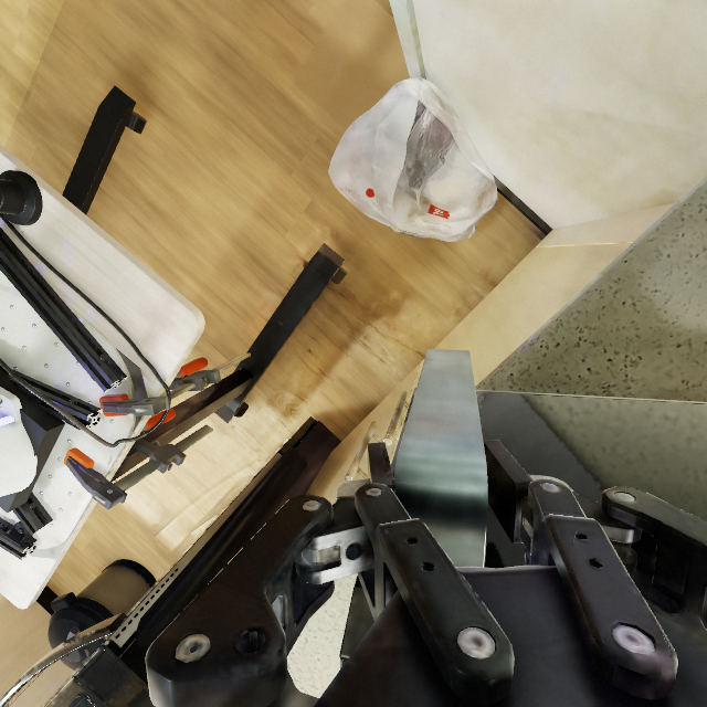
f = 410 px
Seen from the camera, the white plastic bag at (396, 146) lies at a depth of 89.4 centimeters.
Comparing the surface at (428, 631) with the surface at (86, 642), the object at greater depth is the surface at (86, 642).
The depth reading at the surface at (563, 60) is 38.0 centimeters.
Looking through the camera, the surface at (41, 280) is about 52.2 centimeters away.
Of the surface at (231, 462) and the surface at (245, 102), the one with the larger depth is the surface at (231, 462).
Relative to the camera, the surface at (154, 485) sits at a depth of 163.1 centimeters.
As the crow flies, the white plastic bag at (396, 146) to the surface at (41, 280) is 71.3 centimeters.
